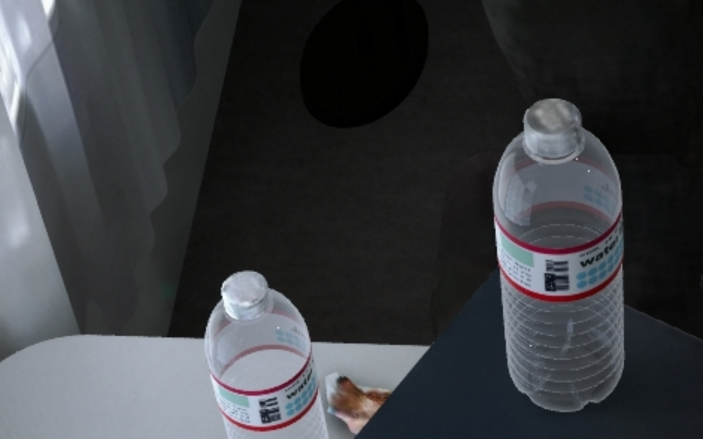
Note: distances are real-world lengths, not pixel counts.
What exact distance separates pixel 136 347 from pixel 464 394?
15.06 inches

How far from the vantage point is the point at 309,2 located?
278.1 cm

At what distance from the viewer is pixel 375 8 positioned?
2715mm

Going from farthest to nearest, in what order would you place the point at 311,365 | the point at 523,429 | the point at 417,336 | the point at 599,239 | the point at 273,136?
the point at 273,136 → the point at 417,336 → the point at 311,365 → the point at 523,429 → the point at 599,239

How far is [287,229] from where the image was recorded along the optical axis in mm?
2504

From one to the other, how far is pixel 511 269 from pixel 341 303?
1398mm

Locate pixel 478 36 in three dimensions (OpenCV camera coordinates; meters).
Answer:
(0.168, -0.242, 2.698)

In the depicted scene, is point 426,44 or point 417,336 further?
point 426,44

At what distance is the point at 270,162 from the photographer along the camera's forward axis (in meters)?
2.58

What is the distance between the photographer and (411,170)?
2547 millimetres

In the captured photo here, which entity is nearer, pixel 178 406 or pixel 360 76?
pixel 178 406

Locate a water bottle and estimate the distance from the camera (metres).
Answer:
(547,251), 0.993 metres

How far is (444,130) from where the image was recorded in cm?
258.8

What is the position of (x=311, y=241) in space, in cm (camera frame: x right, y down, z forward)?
(-4.9, 2.6, 248.6)

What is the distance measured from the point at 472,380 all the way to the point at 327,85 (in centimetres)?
153.4

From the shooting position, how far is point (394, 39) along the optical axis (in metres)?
2.67

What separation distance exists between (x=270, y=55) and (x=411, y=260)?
1.378ft

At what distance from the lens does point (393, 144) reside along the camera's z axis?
101.64 inches
